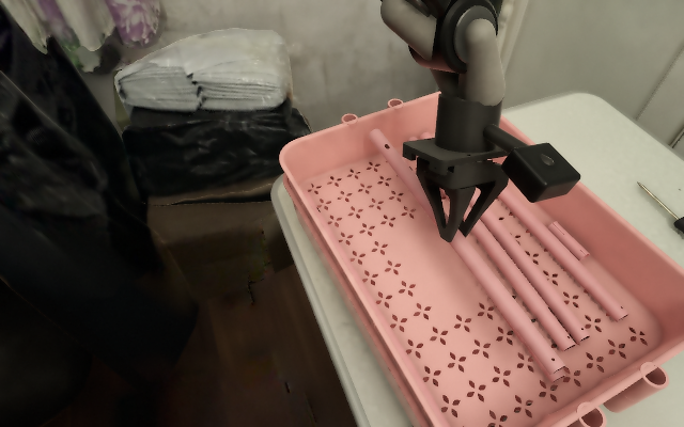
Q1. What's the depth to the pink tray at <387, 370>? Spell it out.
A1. forty-three centimetres

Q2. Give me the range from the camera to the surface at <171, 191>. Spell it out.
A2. one hundred twelve centimetres

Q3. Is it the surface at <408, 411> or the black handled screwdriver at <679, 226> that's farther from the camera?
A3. the black handled screwdriver at <679, 226>

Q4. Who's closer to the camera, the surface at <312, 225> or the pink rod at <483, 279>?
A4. the pink rod at <483, 279>

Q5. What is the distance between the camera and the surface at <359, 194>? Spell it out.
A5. fifty-seven centimetres

